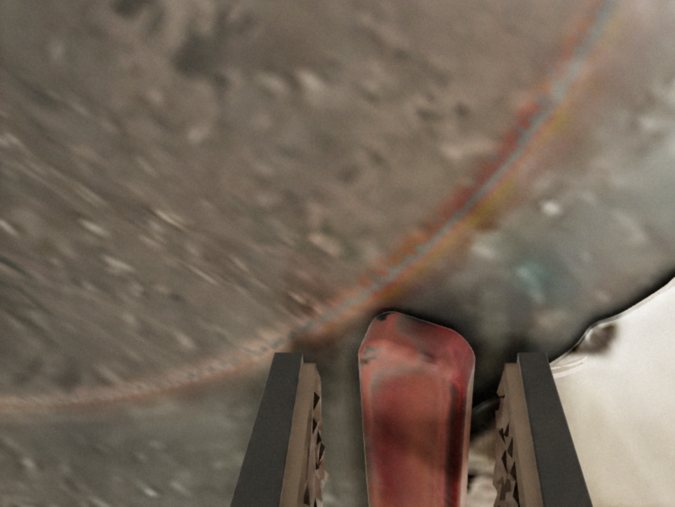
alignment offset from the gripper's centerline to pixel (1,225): 6cm left / 3cm up.
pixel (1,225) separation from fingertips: 7cm.
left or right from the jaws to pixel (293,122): Left.
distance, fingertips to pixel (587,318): 3cm.
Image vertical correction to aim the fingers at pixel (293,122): Up.
